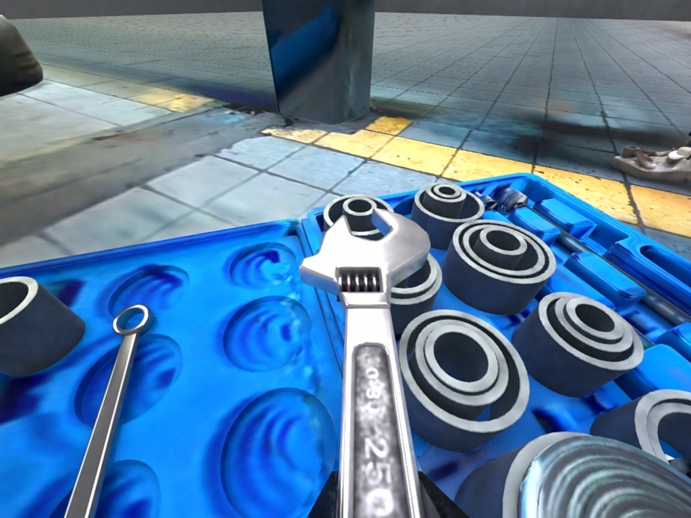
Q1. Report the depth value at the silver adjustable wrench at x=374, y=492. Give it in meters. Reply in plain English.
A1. Somewhere near 0.072 m.

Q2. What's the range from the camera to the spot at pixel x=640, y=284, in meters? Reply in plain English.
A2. The depth is 0.257 m.

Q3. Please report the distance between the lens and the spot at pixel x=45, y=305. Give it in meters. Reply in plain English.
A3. The depth is 0.203 m.

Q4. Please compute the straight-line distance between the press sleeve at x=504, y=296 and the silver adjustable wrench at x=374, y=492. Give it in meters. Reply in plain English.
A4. Roughly 0.211 m in a straight line.

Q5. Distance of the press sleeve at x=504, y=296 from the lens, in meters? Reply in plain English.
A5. Depth: 0.235 m.

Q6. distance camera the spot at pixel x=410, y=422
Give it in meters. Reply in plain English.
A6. Maybe 0.183 m.

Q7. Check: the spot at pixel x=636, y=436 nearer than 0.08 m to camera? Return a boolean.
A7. False

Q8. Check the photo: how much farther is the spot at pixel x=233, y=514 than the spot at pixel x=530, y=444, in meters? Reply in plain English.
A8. 0.032 m.

